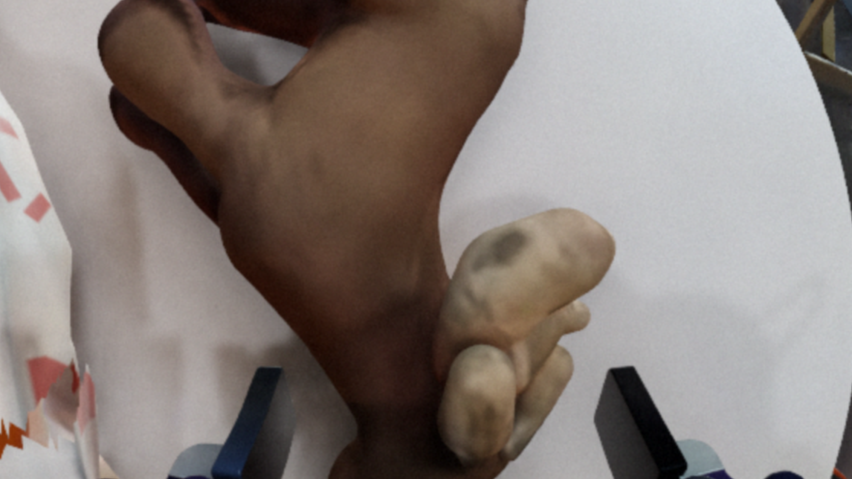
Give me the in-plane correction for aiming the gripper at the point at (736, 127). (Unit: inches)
4.5 inches to the right and 2.7 inches up should do it.

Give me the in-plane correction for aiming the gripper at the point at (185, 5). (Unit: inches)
2.6 inches to the left and 4.0 inches up should do it.

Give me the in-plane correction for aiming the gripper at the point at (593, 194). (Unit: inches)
2.0 inches to the right and 1.6 inches up should do it.

